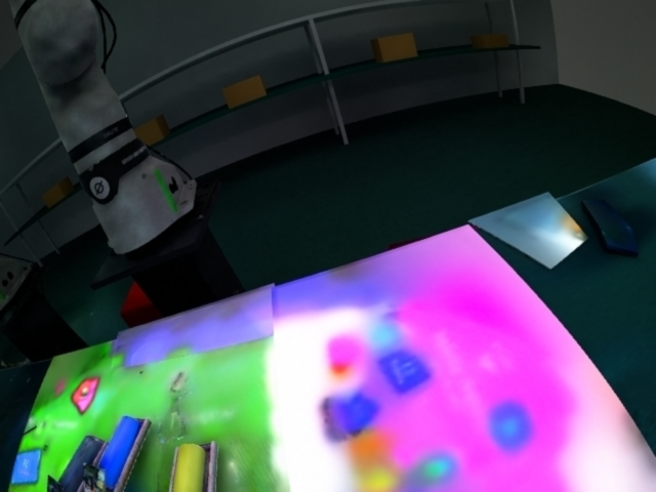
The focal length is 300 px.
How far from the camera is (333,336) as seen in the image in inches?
9.25

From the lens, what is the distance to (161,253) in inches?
15.97

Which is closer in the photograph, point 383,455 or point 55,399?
point 383,455

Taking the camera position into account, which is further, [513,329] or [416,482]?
[513,329]

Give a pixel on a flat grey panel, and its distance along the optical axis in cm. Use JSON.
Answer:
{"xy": [533, 217], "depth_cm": 27.4}

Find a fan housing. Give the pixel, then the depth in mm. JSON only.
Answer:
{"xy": [131, 445], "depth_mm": 169}

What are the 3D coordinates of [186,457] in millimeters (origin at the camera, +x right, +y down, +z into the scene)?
(-93, 138, 149)

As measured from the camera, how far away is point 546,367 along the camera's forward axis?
15.6 cm

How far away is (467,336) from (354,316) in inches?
3.69

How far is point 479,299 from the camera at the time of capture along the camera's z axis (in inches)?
8.67

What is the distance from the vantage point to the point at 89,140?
1.007 feet

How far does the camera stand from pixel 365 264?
0.293 metres

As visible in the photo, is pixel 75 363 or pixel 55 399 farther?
pixel 75 363

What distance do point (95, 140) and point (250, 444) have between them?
40.9cm

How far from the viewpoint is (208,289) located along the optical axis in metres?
0.513

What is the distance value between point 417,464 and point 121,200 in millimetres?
457

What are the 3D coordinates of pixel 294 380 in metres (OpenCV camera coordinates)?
(-0.025, 0.100, 0.210)

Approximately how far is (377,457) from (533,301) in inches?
6.46

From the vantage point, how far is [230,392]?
21.4 centimetres
